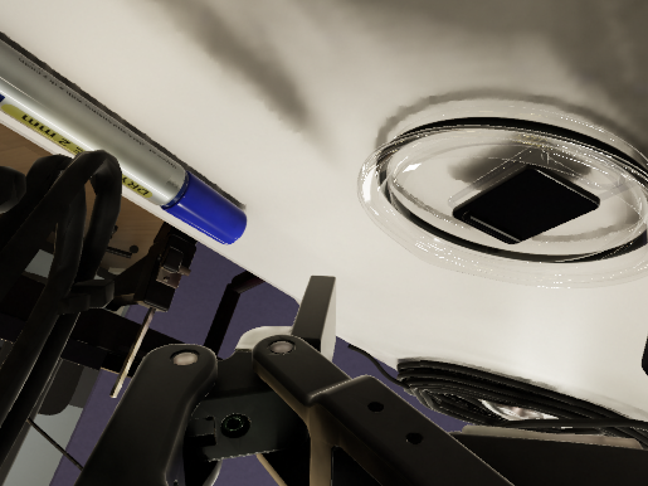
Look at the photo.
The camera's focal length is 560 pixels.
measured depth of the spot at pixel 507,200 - 0.151 m
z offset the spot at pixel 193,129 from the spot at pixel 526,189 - 0.054 m
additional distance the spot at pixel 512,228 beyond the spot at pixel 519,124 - 0.037 m
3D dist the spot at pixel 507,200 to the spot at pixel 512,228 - 0.015 m
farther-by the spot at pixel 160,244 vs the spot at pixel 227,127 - 0.167 m
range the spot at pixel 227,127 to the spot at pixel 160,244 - 0.185 m
